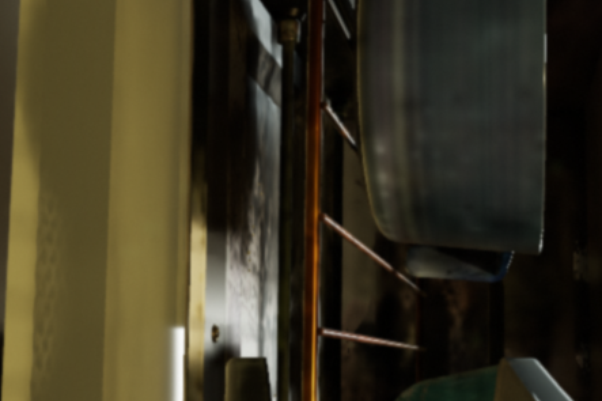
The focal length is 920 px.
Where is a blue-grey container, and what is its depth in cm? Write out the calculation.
Position in the image: (485, 152)
Opposite edges: (353, 84), (546, 84)
Size in pixels = 546 - 353 = 193 px
True size ~ 5.0 cm
Distance = focal length * true size / size in pixels = 920 * 5.0 / 193 = 23.8 cm
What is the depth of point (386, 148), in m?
0.248
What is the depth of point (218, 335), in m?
0.349
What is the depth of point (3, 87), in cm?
21.0
